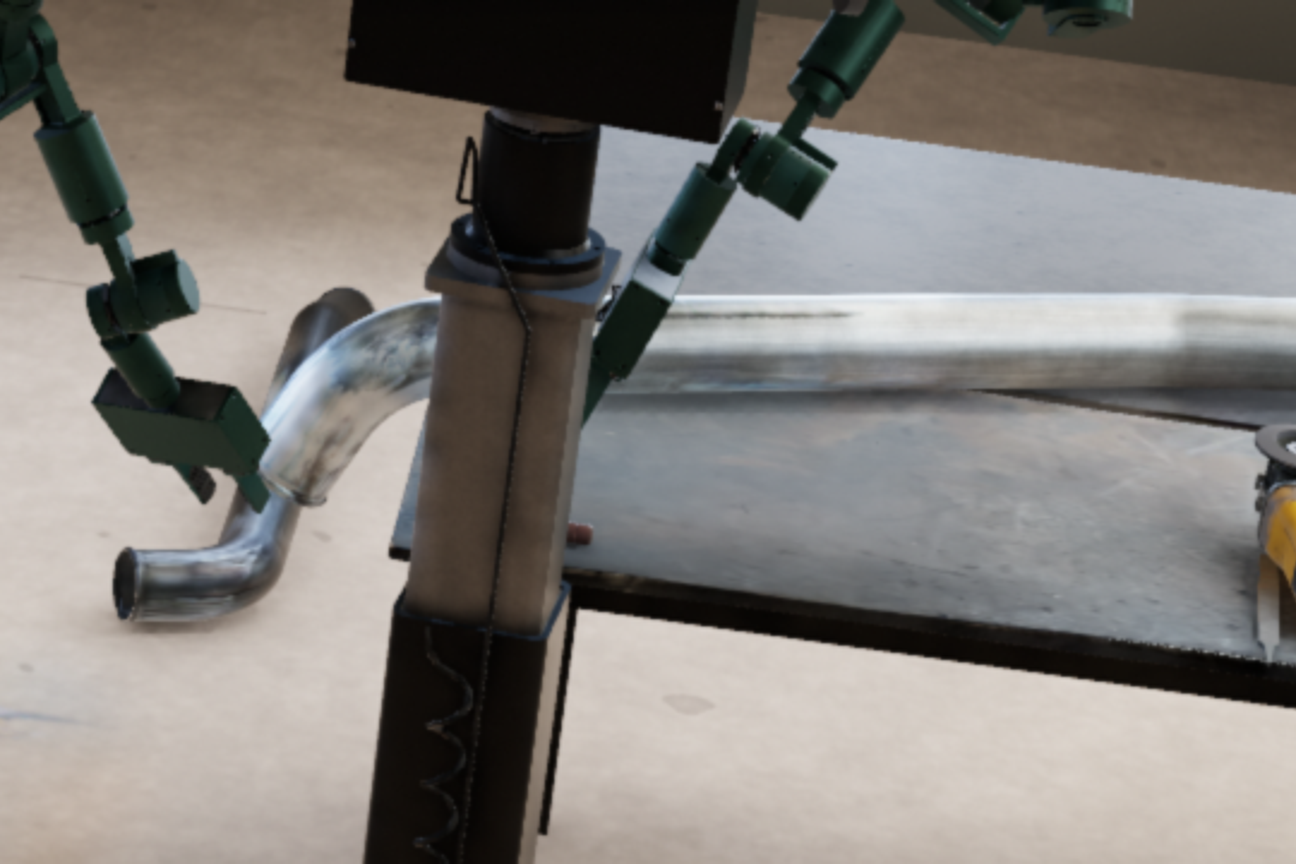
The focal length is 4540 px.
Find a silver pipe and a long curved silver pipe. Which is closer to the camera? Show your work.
Silver pipe: at (212, 591), depth ≈ 616.0 cm
Long curved silver pipe: at (872, 332), depth ≈ 463.1 cm
Depths: 463.1 < 616.0
Closer to the camera: long curved silver pipe
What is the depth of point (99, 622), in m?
6.165
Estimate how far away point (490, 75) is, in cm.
377.2
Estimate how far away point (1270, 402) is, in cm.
480.8
